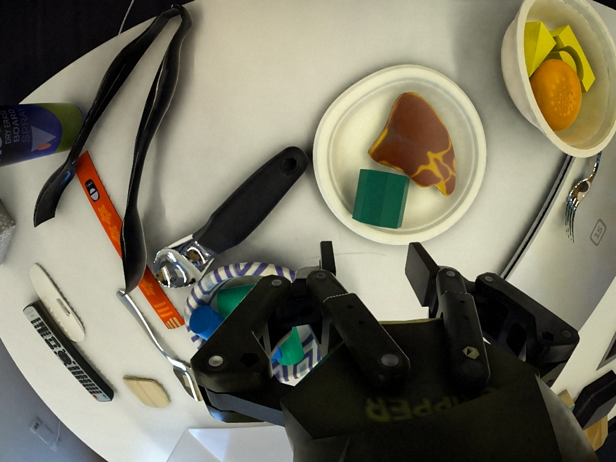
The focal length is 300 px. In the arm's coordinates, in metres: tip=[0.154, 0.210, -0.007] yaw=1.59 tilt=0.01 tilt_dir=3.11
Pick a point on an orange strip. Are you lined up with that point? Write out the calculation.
Orange strip: at (106, 210)
Spot straight below the gripper: (354, 218)
Error right in the picture ≈ -0.242 m
Error up in the picture ≈ 0.003 m
Picture right, in the arm's axes = (cos(yaw), sin(yaw)) = (cos(1.59), sin(1.59)) = (-0.019, 1.000)
Picture up, in the arm's axes = (-sin(yaw), cos(yaw)) = (-1.000, -0.019)
Move = error right × picture right + error up × picture up = -0.242 × (-0.019, 1.000) + 0.003 × (-1.000, -0.019) = (0.002, -0.242) m
Target = tip + move = (0.154, 0.210) + (0.002, -0.242) = (0.156, -0.032) m
Length of the move = √(0.002² + (-0.242)²) = 0.242 m
Lined up (within 0.02 m)? 0.242 ≥ 0.02, so no
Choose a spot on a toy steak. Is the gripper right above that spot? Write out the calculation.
Toy steak: at (418, 154)
Spot straight below the gripper: (354, 218)
Error right in the picture ≈ 0.053 m
Error up in the picture ≈ 0.053 m
Picture right, in the arm's axes = (cos(yaw), sin(yaw)) = (cos(1.59), sin(1.59)) = (-0.019, 1.000)
Picture up, in the arm's axes = (-sin(yaw), cos(yaw)) = (-1.000, -0.019)
Move = error right × picture right + error up × picture up = 0.053 × (-0.019, 1.000) + 0.053 × (-1.000, -0.019) = (-0.054, 0.052) m
Target = tip + move = (0.154, 0.210) + (-0.054, 0.052) = (0.100, 0.262) m
Length of the move = √((-0.054)² + 0.052²) = 0.075 m
Lined up (within 0.02 m)? 0.075 ≥ 0.02, so no
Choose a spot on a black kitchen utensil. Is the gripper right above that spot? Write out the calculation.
Black kitchen utensil: at (135, 247)
Spot straight below the gripper: (354, 218)
Error right in the picture ≈ -0.193 m
Error up in the picture ≈ -0.024 m
Picture right, in the arm's axes = (cos(yaw), sin(yaw)) = (cos(1.59), sin(1.59)) = (-0.019, 1.000)
Picture up, in the arm's axes = (-sin(yaw), cos(yaw)) = (-1.000, -0.019)
Move = error right × picture right + error up × picture up = -0.193 × (-0.019, 1.000) + (-0.024) × (-1.000, -0.019) = (0.028, -0.193) m
Target = tip + move = (0.154, 0.210) + (0.028, -0.193) = (0.182, 0.017) m
Length of the move = √(0.028² + (-0.193)²) = 0.195 m
Lined up (within 0.02 m)? 0.195 ≥ 0.02, so no
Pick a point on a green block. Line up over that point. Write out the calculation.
Green block: at (386, 200)
Spot straight below the gripper: (354, 218)
Error right in the picture ≈ 0.020 m
Error up in the picture ≈ 0.021 m
Picture right, in the arm's axes = (cos(yaw), sin(yaw)) = (cos(1.59), sin(1.59)) = (-0.019, 1.000)
Picture up, in the arm's axes = (-sin(yaw), cos(yaw)) = (-1.000, -0.019)
Move = error right × picture right + error up × picture up = 0.020 × (-0.019, 1.000) + 0.021 × (-1.000, -0.019) = (-0.021, 0.020) m
Target = tip + move = (0.154, 0.210) + (-0.021, 0.020) = (0.133, 0.230) m
Length of the move = √((-0.021)² + 0.020²) = 0.029 m
Lined up before the move (within 0.02 m)? 0.029 ≥ 0.02, so no
